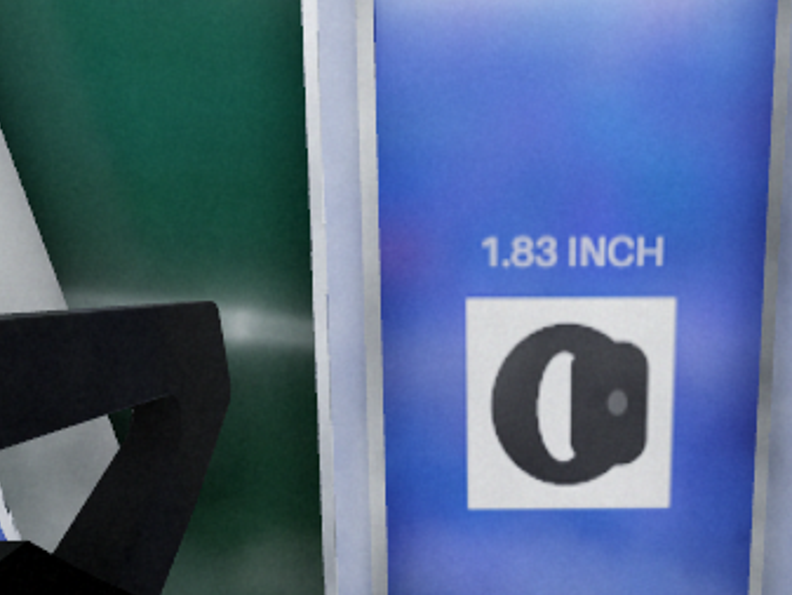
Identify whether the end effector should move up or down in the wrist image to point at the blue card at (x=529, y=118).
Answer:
up
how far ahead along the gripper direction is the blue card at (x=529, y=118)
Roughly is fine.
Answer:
approx. 1 in
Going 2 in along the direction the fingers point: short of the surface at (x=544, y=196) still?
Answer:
no
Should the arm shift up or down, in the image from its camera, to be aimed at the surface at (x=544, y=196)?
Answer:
up
